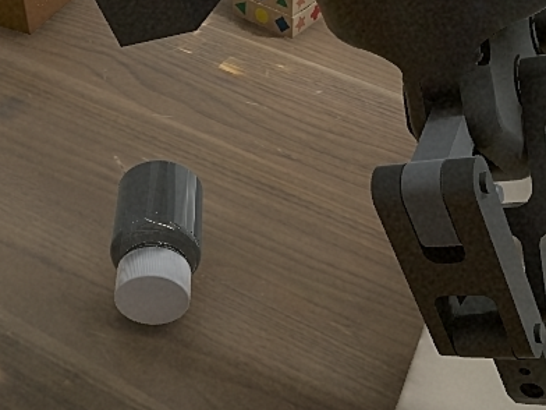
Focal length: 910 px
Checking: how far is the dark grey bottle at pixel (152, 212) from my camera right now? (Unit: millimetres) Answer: 449
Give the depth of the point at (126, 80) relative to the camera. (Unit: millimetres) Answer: 610
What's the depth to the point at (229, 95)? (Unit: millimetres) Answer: 600
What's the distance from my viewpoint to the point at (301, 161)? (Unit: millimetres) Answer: 554
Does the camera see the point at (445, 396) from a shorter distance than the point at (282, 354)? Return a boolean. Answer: True
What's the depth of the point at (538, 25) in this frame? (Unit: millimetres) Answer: 251
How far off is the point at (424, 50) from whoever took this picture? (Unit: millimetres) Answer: 215
